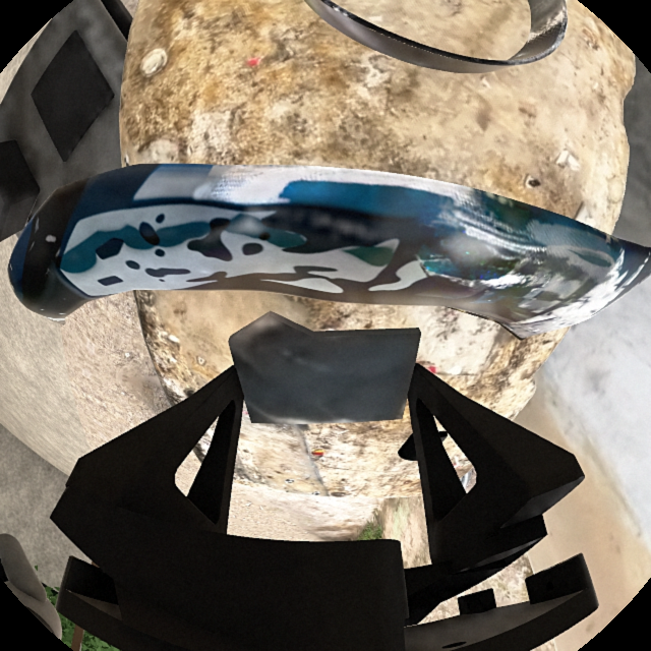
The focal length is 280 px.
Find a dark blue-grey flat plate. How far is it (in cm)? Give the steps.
Position in the image: (371, 374)
Endpoints: (234, 364), (409, 383)
Apparent size = √((409 − 234)² + (383 − 364)²) = 176 px
Physical size ≈ 7.2 cm
Depth = focal length × physical size ÷ apparent size = 280 × 7.2 ÷ 176 = 11.5 cm
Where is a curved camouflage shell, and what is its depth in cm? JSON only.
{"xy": [486, 254], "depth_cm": 11.5}
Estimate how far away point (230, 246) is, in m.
0.124
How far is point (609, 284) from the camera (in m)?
0.115
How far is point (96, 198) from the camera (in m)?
0.108
